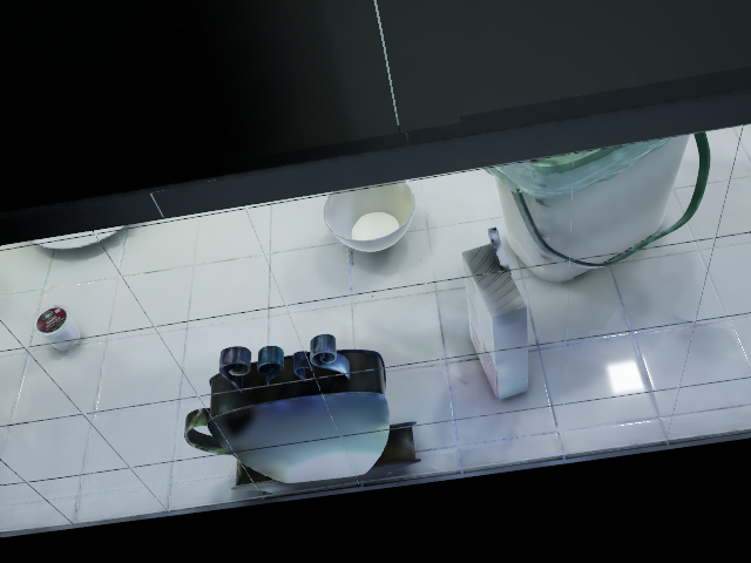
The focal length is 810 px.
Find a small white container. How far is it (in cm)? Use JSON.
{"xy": [58, 319], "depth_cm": 106.8}
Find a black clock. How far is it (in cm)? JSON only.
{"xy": [310, 460], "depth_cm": 85.6}
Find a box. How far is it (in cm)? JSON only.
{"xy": [485, 304], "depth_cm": 82.9}
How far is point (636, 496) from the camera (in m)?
1.027
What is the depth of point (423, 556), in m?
1.139
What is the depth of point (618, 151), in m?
0.845
